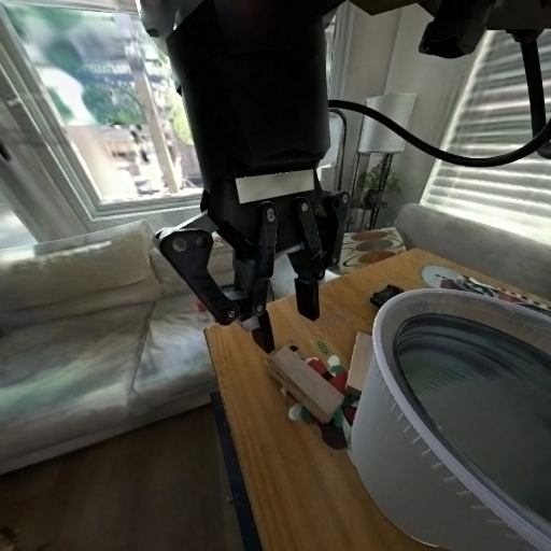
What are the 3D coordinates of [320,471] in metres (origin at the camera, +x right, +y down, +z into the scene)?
(0.037, 0.162, 0.161)

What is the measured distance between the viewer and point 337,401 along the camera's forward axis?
17.6cm

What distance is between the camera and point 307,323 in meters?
0.29

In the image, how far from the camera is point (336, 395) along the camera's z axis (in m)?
0.18

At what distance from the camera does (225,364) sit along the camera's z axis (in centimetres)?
24.0

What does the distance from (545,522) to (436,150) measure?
17.7 cm

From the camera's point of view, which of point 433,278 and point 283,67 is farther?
point 433,278

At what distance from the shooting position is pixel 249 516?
482mm

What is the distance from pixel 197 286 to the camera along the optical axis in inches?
3.79

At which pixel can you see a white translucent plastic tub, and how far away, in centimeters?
(392, 443), 9.7 centimeters

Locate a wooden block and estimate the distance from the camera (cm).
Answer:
(324, 393), 18.3 cm

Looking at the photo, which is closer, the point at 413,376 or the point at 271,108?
the point at 271,108

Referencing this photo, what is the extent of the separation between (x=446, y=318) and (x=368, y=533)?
0.520 ft

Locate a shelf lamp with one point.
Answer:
(373, 129)

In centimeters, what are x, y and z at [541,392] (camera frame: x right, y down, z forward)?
(15.0, 6.6, 11.0)

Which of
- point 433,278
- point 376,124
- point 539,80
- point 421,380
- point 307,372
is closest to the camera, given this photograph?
point 539,80

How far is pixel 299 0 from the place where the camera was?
0.223ft

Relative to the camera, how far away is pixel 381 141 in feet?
4.55

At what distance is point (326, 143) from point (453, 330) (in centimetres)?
14.8

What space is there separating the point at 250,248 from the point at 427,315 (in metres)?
0.13
